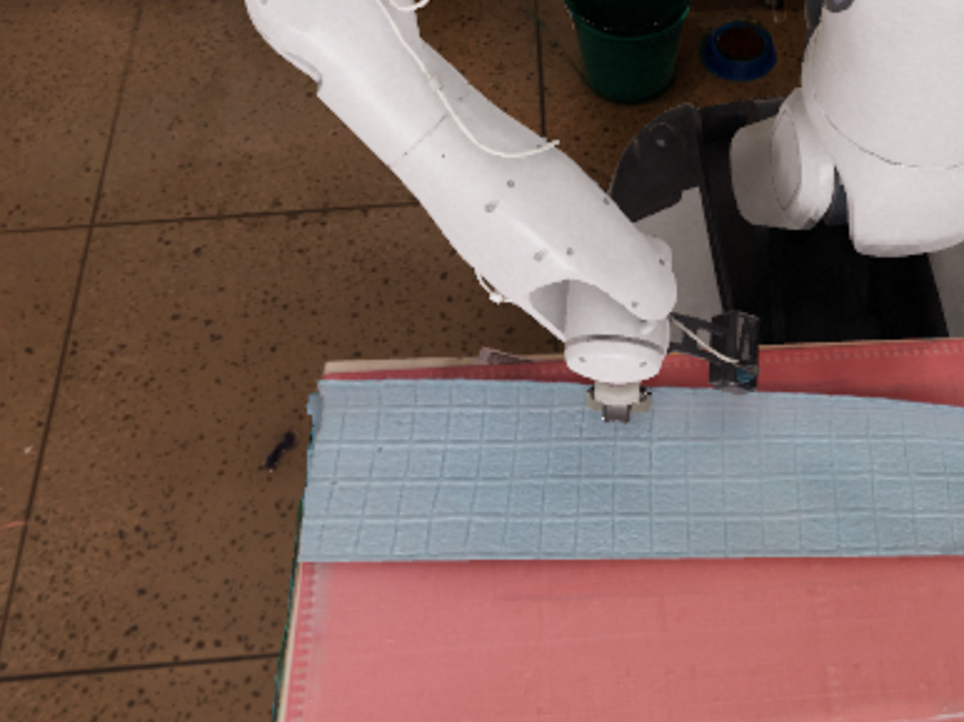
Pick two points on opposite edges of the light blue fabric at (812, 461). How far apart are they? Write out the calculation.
Actual size ≈ 15.5 cm
Opposite edges: (812, 392), (814, 556)
Size in the image = sqrt((814 - 812)^2 + (556 - 392)^2) = 164 px
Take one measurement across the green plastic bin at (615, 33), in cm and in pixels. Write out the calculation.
Actual size ≈ 22.0 cm
Opposite edges: (572, 18), (681, 38)
Size in the image = sqrt((681 - 572)^2 + (38 - 18)^2) = 111 px
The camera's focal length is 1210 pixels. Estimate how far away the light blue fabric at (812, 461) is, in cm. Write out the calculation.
Depth = focal length * actual size / size in the image = 1210 * 15.5 / 164 = 114.4 cm
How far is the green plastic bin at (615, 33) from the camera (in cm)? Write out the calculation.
Depth = focal length * actual size / size in the image = 1210 * 22.0 / 111 = 239.8 cm
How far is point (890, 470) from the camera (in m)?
1.112
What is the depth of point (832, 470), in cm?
111.3
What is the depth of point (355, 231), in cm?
223.3
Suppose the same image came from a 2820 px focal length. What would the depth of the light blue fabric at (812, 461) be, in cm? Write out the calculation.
Depth = focal length * actual size / size in the image = 2820 * 15.5 / 164 = 266.5 cm
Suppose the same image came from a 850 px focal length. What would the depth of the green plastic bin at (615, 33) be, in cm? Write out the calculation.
Depth = focal length * actual size / size in the image = 850 * 22.0 / 111 = 168.5 cm
